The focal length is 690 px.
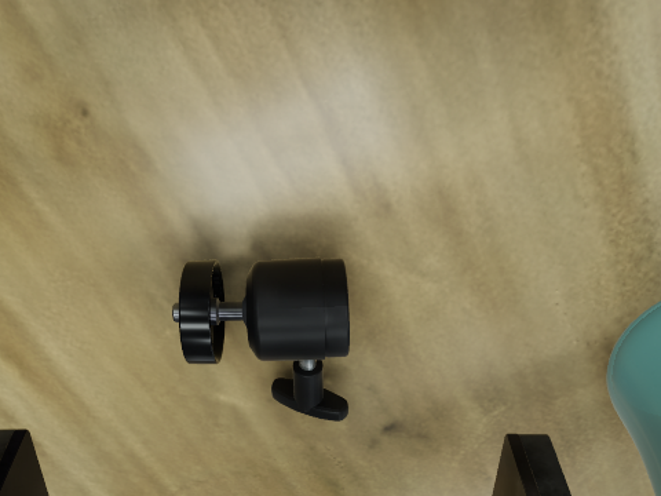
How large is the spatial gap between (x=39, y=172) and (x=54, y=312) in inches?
1.94

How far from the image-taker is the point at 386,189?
195 millimetres

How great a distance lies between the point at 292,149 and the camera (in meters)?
0.188

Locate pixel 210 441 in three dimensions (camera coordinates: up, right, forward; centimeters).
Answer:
(-7.0, -4.4, 24.9)

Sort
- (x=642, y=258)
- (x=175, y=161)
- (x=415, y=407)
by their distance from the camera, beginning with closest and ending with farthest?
(x=175, y=161)
(x=642, y=258)
(x=415, y=407)

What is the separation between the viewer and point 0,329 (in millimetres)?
218

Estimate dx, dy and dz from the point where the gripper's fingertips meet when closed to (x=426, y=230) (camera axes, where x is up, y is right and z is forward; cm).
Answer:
(3.8, 3.9, 7.3)

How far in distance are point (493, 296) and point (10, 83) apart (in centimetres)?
15.1

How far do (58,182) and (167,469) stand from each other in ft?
0.400

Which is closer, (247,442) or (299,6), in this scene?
(299,6)

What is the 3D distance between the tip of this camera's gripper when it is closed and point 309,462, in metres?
0.135

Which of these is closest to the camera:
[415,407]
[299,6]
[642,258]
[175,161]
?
[299,6]

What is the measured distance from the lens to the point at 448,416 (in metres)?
0.246

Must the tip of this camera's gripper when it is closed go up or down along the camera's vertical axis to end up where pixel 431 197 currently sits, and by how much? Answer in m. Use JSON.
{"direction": "up", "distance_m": 0.048}

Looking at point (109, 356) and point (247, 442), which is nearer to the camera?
point (109, 356)

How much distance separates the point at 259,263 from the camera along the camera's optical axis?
19.3 centimetres

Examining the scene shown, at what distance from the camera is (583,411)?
0.809 feet

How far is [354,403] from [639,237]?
10.5cm

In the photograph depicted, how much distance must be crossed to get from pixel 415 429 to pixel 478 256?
7.5 cm

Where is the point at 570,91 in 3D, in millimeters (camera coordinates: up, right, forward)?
(40, 62, 182)

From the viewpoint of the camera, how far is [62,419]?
9.47 inches

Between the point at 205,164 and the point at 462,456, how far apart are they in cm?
14.7

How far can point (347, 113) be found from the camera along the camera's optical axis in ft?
0.599

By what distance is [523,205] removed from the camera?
200mm

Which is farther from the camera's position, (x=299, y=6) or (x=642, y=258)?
(x=642, y=258)

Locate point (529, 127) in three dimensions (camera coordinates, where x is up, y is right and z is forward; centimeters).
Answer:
(3.2, 5.3, 18.7)

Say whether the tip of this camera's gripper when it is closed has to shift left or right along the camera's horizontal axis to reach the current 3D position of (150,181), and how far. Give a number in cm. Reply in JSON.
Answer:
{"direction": "left", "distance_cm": 3.9}
